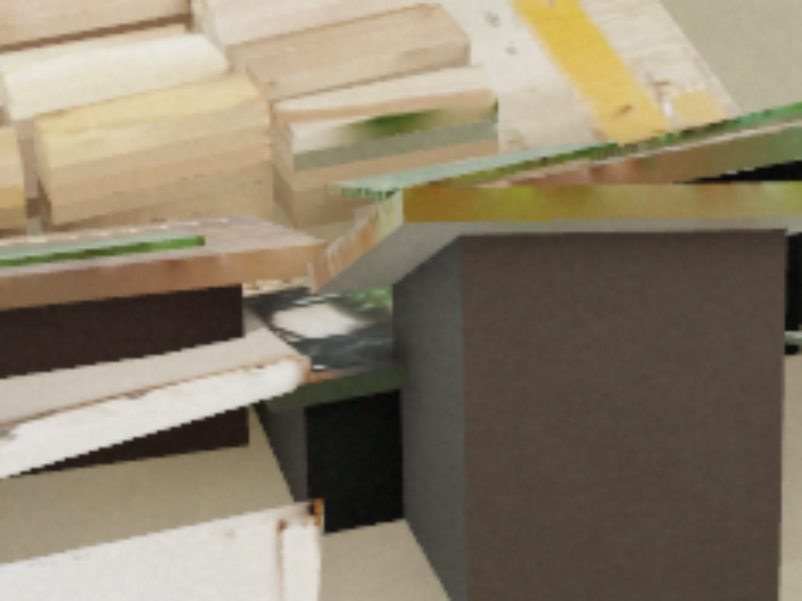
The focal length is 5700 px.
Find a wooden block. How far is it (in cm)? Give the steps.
Pixel: (172, 107)
Opposite edges: (38, 142), (262, 95)
Size in pixels = sqrt((262 - 38)**2 + (142 - 95)**2) = 229 px
Actual size ~ 15.3 cm
Depth = focal length * actual size / size in pixels = 5700 * 15.3 / 229 = 380.8 cm
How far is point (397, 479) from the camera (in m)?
3.58
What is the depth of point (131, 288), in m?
3.52
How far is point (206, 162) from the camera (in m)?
3.82
